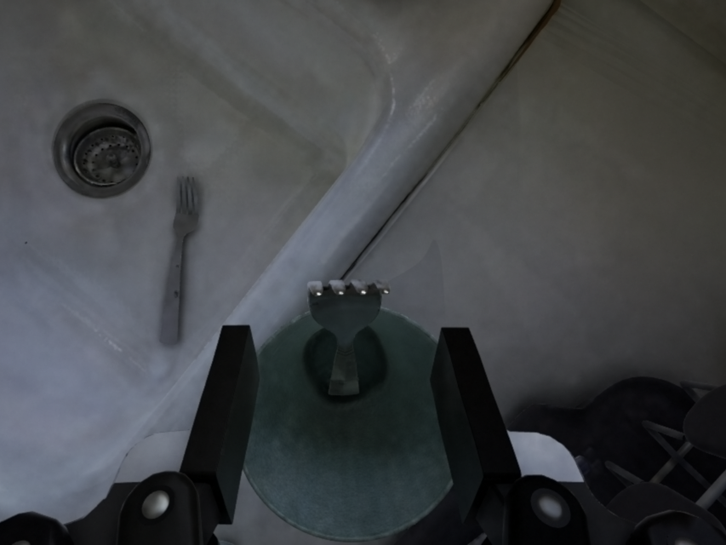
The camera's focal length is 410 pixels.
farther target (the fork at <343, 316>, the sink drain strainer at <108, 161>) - The sink drain strainer
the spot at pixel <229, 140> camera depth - 46 centimetres
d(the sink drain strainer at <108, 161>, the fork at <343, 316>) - 47 centimetres
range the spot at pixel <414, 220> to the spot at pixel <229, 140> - 28 centimetres
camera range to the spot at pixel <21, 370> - 34 centimetres
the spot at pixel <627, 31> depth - 30 centimetres
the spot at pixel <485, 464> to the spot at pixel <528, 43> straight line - 31 centimetres
